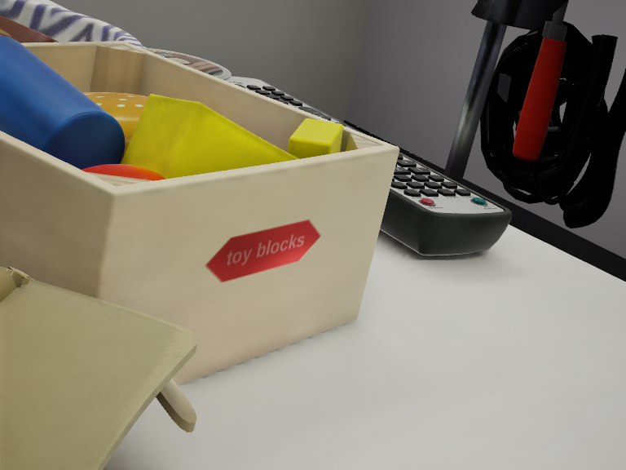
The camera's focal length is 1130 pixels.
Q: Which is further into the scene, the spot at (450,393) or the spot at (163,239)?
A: spot at (450,393)
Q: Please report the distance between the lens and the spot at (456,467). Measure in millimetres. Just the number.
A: 310
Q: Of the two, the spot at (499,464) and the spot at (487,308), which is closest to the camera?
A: spot at (499,464)
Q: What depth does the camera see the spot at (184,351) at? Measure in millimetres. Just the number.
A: 222
